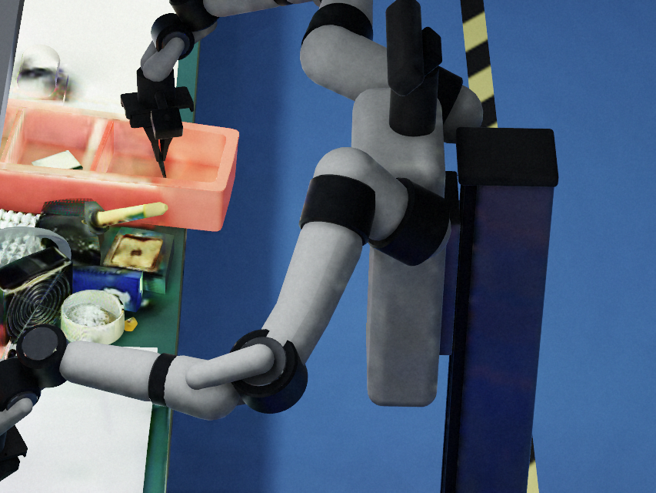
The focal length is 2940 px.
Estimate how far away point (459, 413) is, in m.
4.004
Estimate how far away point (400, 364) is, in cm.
389.8
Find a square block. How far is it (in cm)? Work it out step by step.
Pixel: (134, 251)
Edges: (117, 247), (159, 255)
Apparent size = √((159 − 117)² + (255 − 247)²) = 43 px
Real size ≈ 6.3 cm
Distance = focal length × real size ÷ apparent size = 2940 × 6.3 ÷ 43 = 430.7 cm
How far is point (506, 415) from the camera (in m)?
3.993
